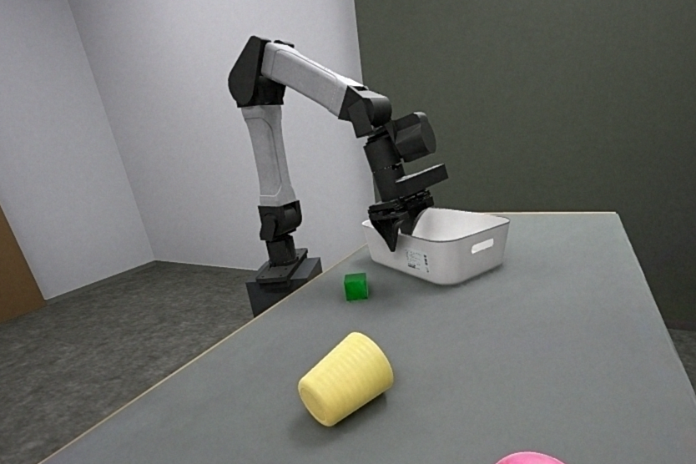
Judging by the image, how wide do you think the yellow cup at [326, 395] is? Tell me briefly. roughly 66 mm
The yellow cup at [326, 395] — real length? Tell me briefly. Maybe 101 mm.
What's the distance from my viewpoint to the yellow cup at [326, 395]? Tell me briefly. 379 mm, roughly.
